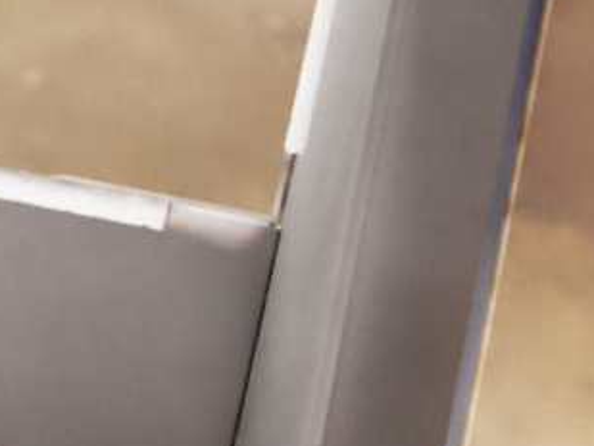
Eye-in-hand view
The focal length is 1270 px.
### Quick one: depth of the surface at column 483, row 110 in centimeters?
11.5

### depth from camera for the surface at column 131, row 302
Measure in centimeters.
13.5

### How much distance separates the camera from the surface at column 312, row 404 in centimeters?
11.8

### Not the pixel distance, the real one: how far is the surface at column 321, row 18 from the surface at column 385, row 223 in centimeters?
3.0

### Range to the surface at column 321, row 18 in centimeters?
13.6

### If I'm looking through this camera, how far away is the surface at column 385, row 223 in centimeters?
11.6

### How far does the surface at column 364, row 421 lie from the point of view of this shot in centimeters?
11.6

